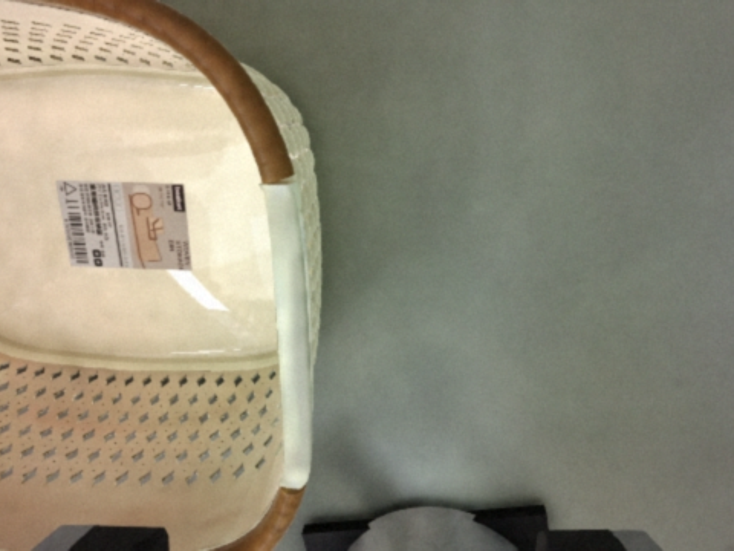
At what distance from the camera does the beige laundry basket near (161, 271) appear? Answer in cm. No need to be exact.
About 34 centimeters.
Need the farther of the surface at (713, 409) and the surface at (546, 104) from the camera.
The surface at (713, 409), by depth.
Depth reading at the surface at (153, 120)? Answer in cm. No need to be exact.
Approximately 31 centimeters.
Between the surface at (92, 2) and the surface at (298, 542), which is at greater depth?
The more distant is the surface at (298, 542).
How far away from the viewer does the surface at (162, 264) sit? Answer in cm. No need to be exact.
34 centimeters.
